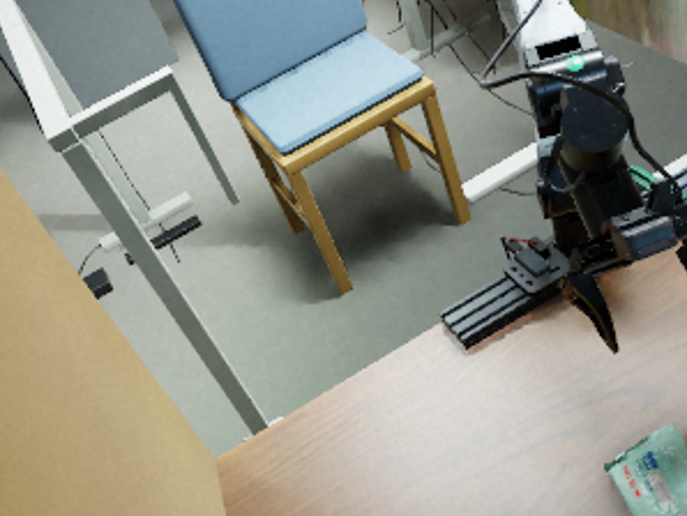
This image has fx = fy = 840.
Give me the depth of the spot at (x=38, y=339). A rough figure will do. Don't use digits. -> Sixty-three centimetres.
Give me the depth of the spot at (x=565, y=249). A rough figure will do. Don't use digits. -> One hundred two centimetres.
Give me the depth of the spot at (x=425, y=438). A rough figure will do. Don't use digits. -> Ninety-three centimetres.
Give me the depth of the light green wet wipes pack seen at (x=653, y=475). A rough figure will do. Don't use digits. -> Seventy-eight centimetres.
